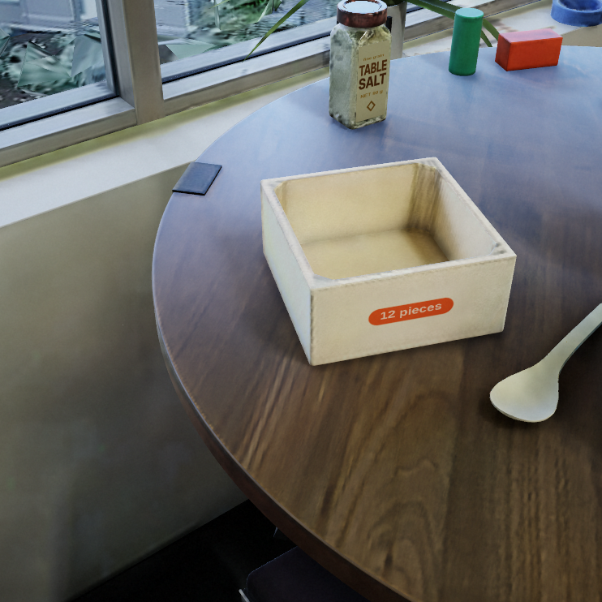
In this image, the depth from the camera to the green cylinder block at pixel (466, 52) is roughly 34.7 in.
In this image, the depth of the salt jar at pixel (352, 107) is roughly 30.8 in.
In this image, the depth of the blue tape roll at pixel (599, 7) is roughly 62.2 in.
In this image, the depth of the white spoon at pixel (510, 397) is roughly 20.3 in.
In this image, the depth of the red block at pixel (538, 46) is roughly 35.3 in.
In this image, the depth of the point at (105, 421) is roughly 51.9 in.
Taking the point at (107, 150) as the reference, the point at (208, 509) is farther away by 16.5 in.
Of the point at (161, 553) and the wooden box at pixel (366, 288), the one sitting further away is the point at (161, 553).
